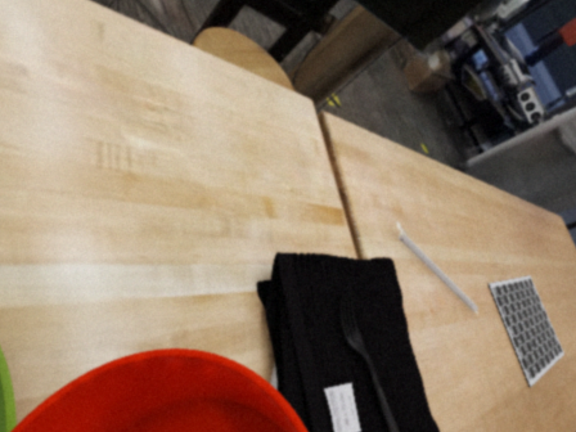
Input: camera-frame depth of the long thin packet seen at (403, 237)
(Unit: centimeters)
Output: 56.4 centimeters or so.
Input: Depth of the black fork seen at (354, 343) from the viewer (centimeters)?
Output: It's roughly 36.1 centimeters from the lens.
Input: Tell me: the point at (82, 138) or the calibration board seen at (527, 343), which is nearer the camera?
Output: The point at (82, 138) sits closer.
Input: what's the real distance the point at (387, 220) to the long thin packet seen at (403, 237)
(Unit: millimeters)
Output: Close to 35 millimeters.
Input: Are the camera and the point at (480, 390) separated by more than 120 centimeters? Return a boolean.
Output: false
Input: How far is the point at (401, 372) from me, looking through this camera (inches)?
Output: About 15.0 inches.
